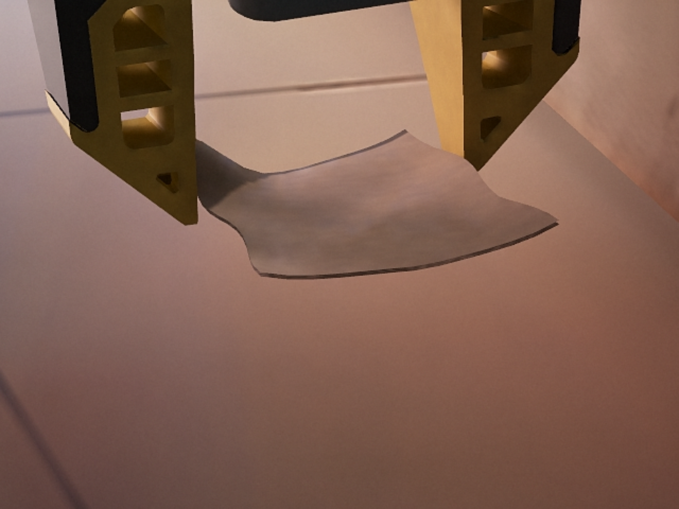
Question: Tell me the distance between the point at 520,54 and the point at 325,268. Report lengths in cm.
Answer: 8.8 cm.

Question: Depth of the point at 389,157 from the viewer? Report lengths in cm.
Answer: 54.6 cm.

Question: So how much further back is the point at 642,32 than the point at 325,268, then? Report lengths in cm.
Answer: 37.0 cm.

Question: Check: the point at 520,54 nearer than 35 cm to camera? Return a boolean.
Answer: False

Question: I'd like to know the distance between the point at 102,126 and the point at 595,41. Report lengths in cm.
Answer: 38.6 cm.

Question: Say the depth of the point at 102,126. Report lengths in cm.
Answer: 49.8 cm.

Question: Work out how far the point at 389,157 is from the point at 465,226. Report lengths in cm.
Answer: 6.9 cm.

